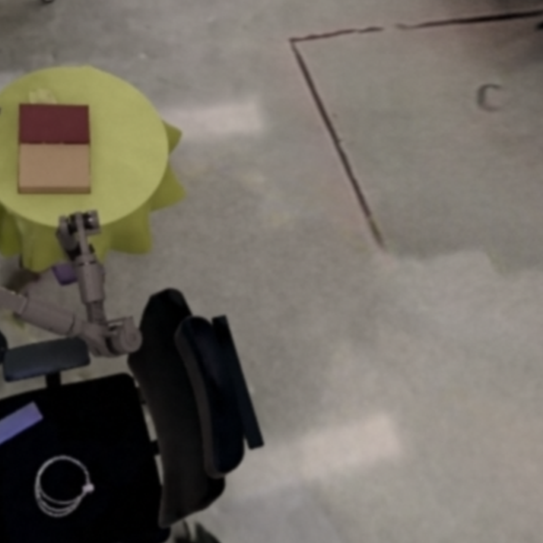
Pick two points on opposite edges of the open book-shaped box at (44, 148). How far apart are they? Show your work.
Physical size ~ 21.2 cm
Edge pixels: (18, 148), (88, 148)
Apparent size = 88 - 18 = 70 px
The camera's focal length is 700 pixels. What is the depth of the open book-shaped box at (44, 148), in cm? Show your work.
Distance from the camera = focal length * physical size / apparent size = 700 * 21.2 / 70 = 212.0 cm
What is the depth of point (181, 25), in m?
3.494
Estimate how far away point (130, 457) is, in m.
2.049
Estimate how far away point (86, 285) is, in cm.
159.2
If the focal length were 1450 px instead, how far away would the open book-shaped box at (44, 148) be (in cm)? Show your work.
Distance from the camera = focal length * physical size / apparent size = 1450 * 21.2 / 70 = 439.1 cm
